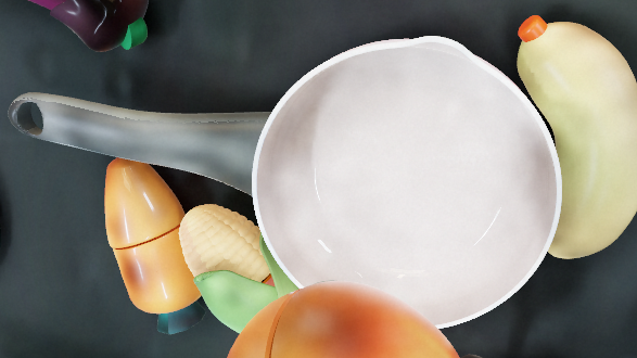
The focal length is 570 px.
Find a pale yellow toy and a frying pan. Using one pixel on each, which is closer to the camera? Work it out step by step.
Pale yellow toy: at (597, 106), depth: about 19.1 cm
Frying pan: at (445, 208), depth: about 24.3 cm
Depths: 19.1 < 24.3
Closer: pale yellow toy
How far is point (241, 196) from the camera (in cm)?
25.4
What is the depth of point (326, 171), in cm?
24.1
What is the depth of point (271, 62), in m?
0.225
